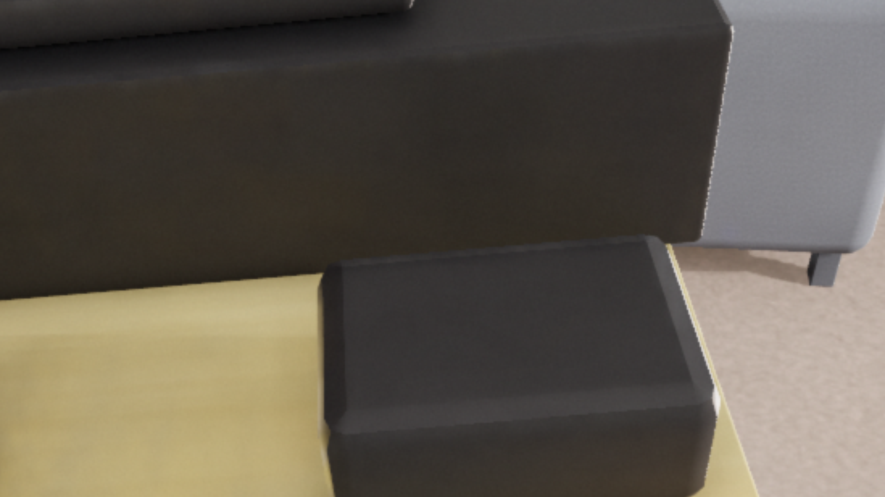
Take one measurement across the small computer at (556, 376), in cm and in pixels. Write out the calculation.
Physical span ~ 10.2 cm
Opposite edges: (317, 396), (707, 364)
Apparent span = sqrt((707 - 317)**2 + (396 - 364)**2) = 391 px
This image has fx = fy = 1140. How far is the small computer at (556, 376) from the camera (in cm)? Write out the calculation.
Distance from the camera = focal length * physical span / apparent span = 1140 * 10.2 / 391 = 29.7 cm
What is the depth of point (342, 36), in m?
0.35
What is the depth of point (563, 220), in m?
0.39
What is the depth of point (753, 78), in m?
1.66
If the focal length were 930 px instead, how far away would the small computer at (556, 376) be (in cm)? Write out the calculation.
Distance from the camera = focal length * physical span / apparent span = 930 * 10.2 / 391 = 24.3 cm
